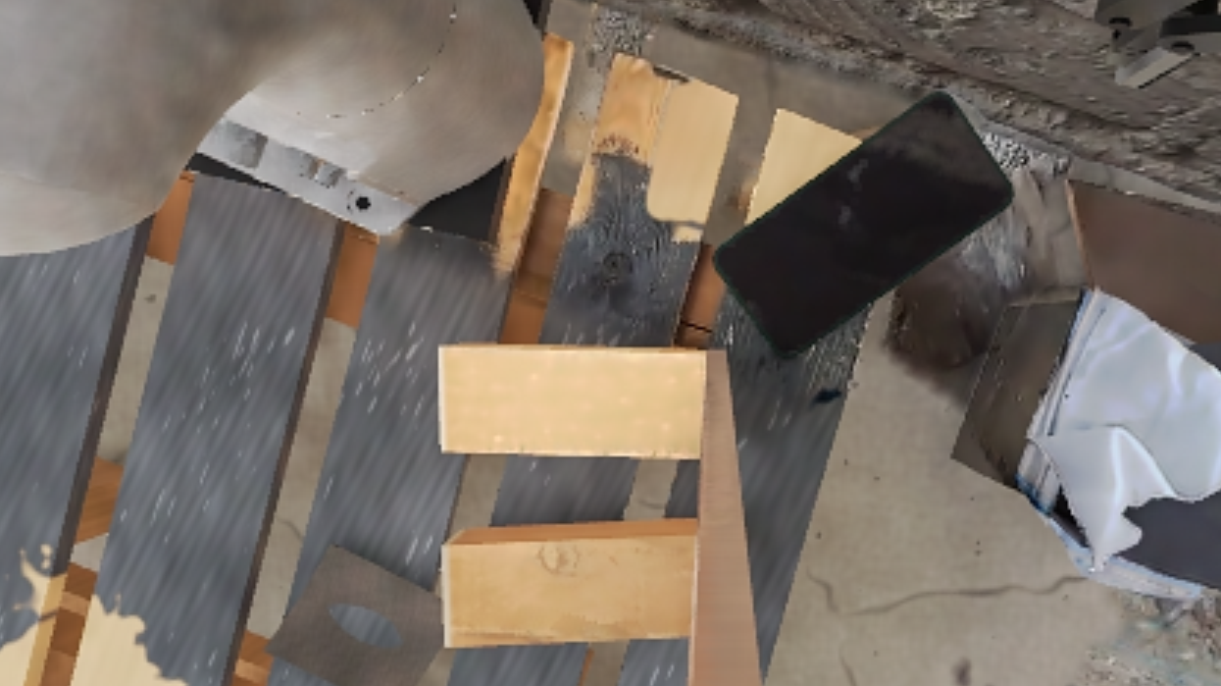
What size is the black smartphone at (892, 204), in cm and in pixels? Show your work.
True span ≈ 16.9 cm
Edge pixels: (744, 310), (982, 141)
Span in the image = √((982 - 744)² + (310 - 141)²) = 292 px
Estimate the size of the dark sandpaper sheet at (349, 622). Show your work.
True span ≈ 8.8 cm
Edge pixels: (300, 597), (429, 662)
Span in the image = √((429 - 300)² + (662 - 597)²) = 144 px
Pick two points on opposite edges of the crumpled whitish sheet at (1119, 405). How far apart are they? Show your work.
True span ≈ 15.0 cm
Edge pixels: (1074, 333), (1179, 500)
Span in the image = √((1179 - 1074)² + (500 - 333)²) = 197 px
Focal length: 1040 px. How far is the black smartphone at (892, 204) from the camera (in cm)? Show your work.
Distance from the camera = focal length · true span / span in the image = 1040 · 16.9 / 292 = 60.2 cm
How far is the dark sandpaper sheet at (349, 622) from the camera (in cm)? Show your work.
Distance from the camera = focal length · true span / span in the image = 1040 · 8.8 / 144 = 63.6 cm
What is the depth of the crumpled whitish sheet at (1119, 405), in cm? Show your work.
Distance from the camera = focal length · true span / span in the image = 1040 · 15.0 / 197 = 79.2 cm
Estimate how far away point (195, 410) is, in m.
0.634
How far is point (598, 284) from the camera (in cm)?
62.6
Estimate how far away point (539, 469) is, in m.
0.636
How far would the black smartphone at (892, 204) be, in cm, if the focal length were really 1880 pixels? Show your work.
Distance from the camera = focal length · true span / span in the image = 1880 · 16.9 / 292 = 108.8 cm
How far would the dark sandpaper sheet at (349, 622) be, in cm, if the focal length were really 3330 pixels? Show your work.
Distance from the camera = focal length · true span / span in the image = 3330 · 8.8 / 144 = 203.5 cm
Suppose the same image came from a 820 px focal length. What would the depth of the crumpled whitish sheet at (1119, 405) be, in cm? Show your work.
Distance from the camera = focal length · true span / span in the image = 820 · 15.0 / 197 = 62.4 cm
